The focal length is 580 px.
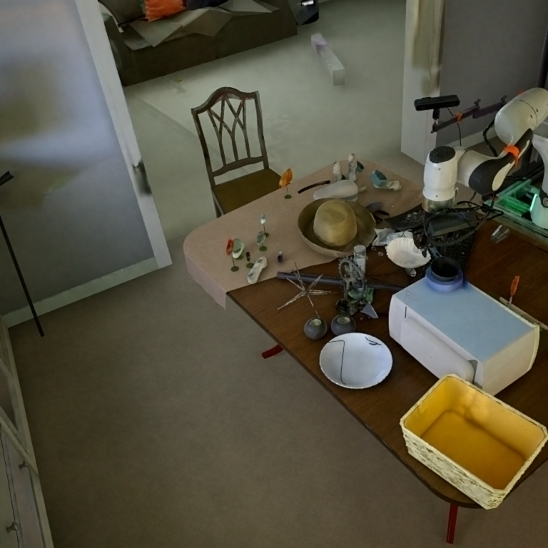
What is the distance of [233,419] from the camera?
8.599 feet

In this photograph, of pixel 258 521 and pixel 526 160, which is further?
pixel 526 160

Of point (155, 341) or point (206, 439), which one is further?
point (155, 341)

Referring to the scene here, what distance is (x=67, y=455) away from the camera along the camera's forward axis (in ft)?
8.44

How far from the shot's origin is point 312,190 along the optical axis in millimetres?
2590

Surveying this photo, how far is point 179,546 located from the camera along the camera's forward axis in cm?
220.3

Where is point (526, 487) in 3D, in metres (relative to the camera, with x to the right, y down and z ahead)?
(0.980, 0.828, 2.230)

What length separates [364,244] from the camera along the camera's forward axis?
88.57 inches

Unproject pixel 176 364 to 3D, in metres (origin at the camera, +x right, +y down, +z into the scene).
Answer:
(-0.493, 0.457, 2.918)

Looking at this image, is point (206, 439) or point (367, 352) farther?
point (206, 439)

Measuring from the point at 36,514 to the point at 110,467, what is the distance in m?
0.36

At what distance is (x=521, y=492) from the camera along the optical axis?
7.276 feet

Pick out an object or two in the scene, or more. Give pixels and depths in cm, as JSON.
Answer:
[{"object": "tan hat", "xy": [327, 224], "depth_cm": 217.6}, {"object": "grey candle holder", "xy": [344, 325], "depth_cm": 186.1}, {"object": "chair", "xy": [227, 190], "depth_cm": 327.9}, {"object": "white plate", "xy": [344, 359], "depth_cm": 181.6}, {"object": "woven basket", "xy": [479, 455], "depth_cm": 152.2}, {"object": "white microwave oven", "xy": [477, 341], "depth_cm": 156.3}]

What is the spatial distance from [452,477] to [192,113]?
2334 millimetres

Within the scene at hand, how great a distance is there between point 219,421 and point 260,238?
915 millimetres

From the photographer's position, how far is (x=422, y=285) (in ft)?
5.75

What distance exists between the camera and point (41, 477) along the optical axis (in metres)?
2.50

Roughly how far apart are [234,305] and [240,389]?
599mm
